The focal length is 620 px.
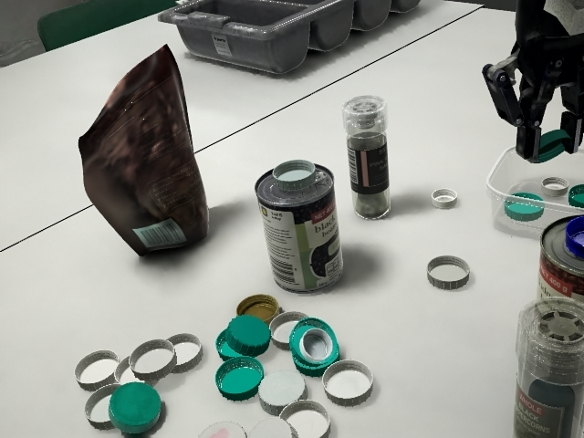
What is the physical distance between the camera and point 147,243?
69.6 centimetres

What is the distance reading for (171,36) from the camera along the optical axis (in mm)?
1420

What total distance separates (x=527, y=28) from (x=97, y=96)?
0.853 m

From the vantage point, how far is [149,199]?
0.670 metres

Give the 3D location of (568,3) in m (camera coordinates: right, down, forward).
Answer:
(0.191, -0.149, 0.430)

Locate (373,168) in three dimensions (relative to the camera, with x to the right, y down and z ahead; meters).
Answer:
(0.087, -0.054, 0.665)

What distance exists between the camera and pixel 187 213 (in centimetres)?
69.2

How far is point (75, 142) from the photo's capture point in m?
0.998

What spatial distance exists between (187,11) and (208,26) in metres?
0.150

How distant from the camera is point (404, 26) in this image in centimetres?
124.8

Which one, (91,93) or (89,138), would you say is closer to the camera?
(89,138)

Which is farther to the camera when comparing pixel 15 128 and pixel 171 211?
pixel 15 128

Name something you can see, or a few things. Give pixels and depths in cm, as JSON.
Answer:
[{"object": "dark green cap", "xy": [550, 142], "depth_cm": 58.5}, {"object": "small jar", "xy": [364, 168], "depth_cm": 66.6}, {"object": "small white cap", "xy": [560, 190], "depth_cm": 68.1}, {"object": "brown pouch", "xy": [158, 183], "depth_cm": 67.3}, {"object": "tin can", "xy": [317, 266], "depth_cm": 59.6}]

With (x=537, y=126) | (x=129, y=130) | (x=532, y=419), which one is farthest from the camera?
(x=129, y=130)

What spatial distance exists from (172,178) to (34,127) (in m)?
0.518

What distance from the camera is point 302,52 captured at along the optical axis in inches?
44.48

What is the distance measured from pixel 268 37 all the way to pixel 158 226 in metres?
0.468

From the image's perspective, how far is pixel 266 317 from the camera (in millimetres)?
591
